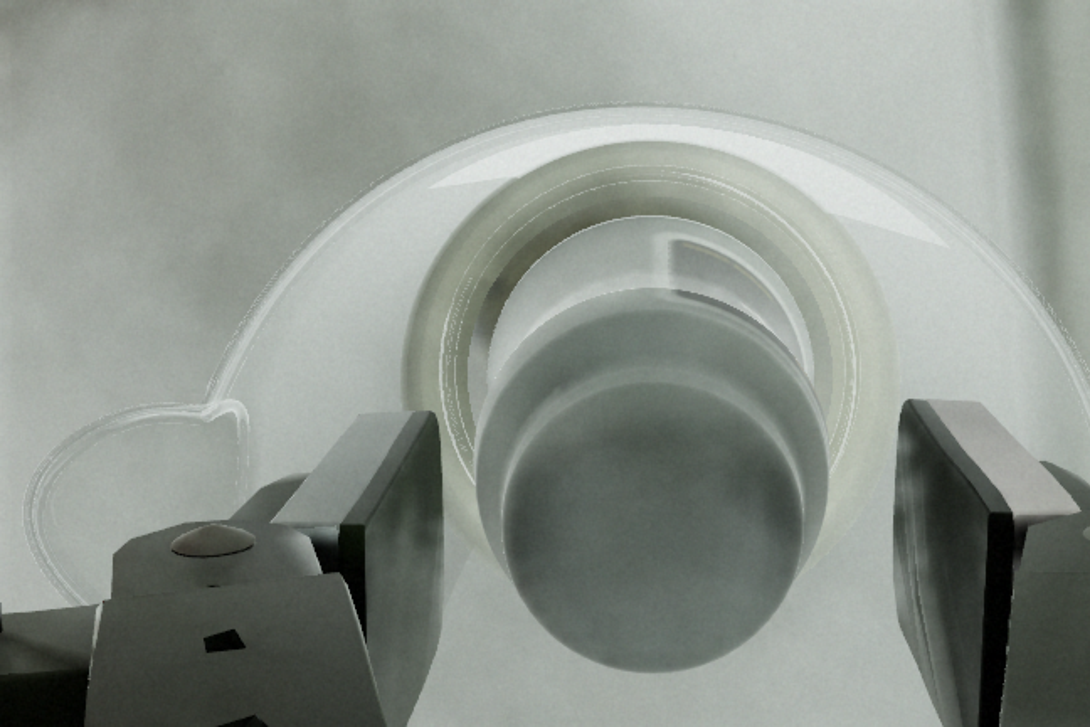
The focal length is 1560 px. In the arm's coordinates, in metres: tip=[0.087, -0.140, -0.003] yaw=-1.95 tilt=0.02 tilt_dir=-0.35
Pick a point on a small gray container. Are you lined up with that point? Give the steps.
Small gray container: at (594, 362)
Spot straight below the gripper: (660, 349)
Gap right in the image: about -0.007 m
Gap up in the image: about 0.011 m
Image right, in the arm's axes = (cos(yaw), sin(yaw)) = (cos(-1.95), sin(-1.95)) = (-0.370, -0.929)
Image up, in the arm's axes = (-sin(yaw), cos(yaw)) = (0.929, -0.370)
Move = gap right * image right + gap up * image up = -0.007 * (-0.370, -0.929) + 0.011 * (0.929, -0.370) = (0.013, 0.002) m
Goal = tip + move = (0.087, -0.140) + (0.013, 0.002) = (0.100, -0.138) m
Length of the move = sqrt(0.013^2 + 0.002^2) = 0.013 m
Lined up (within 0.02 m)? 0.013 < 0.02, so yes
